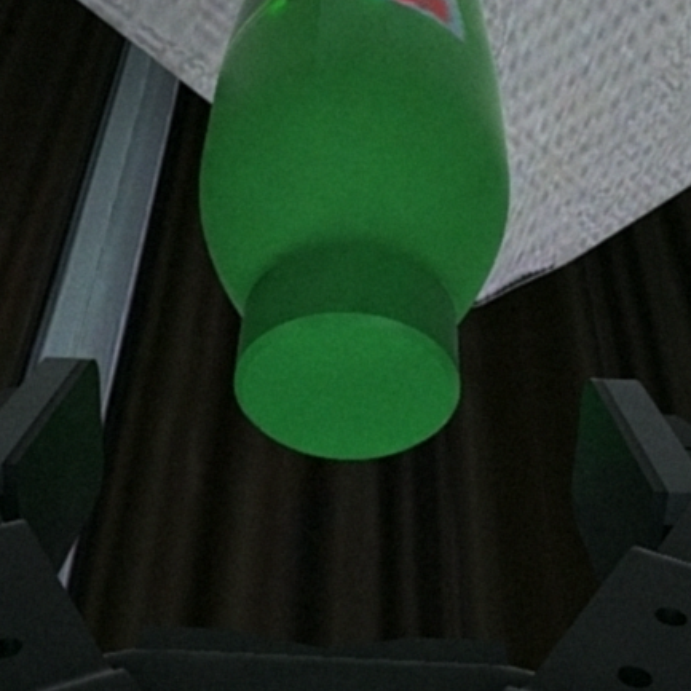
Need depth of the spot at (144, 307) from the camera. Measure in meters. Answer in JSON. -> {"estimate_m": 0.575}
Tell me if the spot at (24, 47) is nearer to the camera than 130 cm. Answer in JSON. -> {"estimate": true}
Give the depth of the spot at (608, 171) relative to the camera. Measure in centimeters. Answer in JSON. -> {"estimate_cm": 53.0}
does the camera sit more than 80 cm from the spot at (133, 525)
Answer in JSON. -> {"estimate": false}
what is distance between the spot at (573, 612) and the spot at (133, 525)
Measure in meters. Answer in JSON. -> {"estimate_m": 0.211}
